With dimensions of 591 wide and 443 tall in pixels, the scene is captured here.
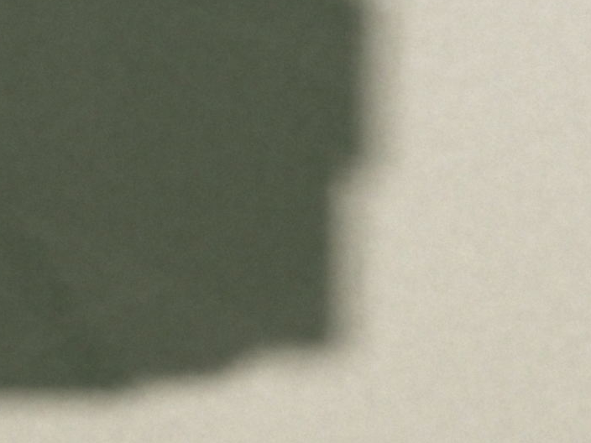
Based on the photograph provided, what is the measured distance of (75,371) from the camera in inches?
5.69

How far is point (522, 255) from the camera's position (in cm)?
13.8

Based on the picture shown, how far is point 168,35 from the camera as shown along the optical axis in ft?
0.411

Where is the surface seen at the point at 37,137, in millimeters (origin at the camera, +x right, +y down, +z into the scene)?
(-26, -8, 130)

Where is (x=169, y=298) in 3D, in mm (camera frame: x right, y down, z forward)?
(-13, 8, 140)

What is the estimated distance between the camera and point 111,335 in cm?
14.2

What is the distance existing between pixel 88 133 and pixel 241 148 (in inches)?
0.61

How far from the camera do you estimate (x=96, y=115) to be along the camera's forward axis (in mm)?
129

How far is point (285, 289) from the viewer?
139mm

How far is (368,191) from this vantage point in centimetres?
13.4

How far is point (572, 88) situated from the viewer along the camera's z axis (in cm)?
12.8

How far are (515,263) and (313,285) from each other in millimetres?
22

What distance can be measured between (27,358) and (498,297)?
0.052 metres

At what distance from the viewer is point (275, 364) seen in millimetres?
144

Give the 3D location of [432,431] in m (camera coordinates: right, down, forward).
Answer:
(0.016, 0.024, 0.149)

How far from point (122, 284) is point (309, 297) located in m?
0.020

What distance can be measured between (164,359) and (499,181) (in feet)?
0.137
